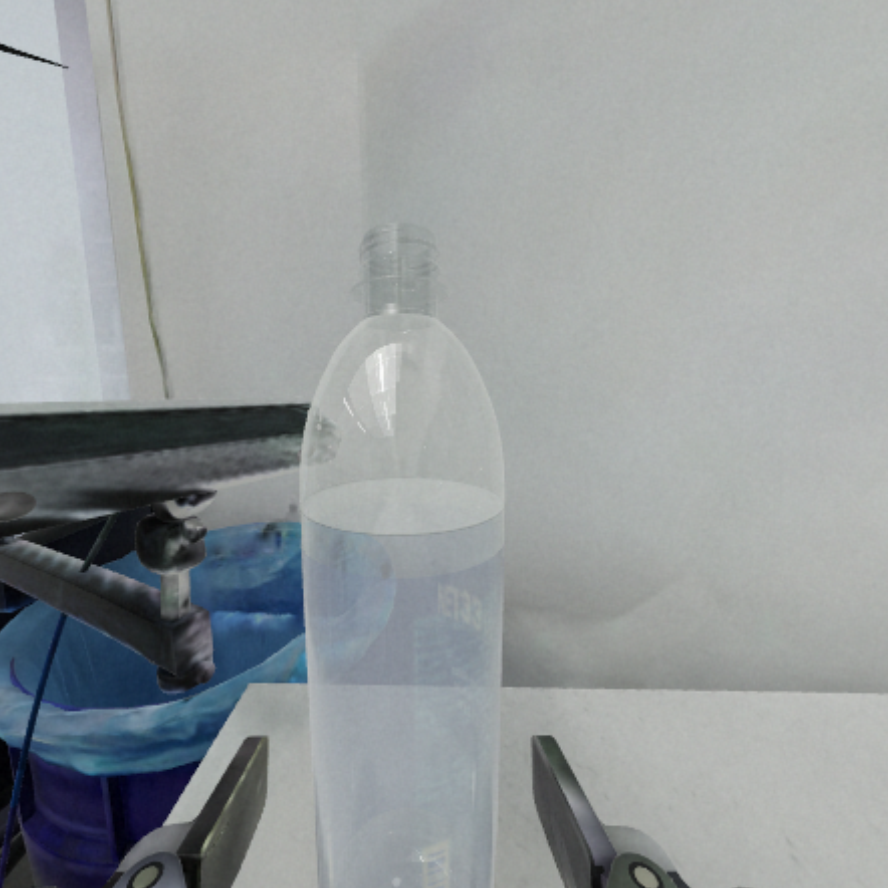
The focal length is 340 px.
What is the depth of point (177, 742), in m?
0.315
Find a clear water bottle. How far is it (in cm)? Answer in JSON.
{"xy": [432, 547], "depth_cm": 9.1}
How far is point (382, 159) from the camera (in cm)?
74.9
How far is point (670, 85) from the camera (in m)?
0.395
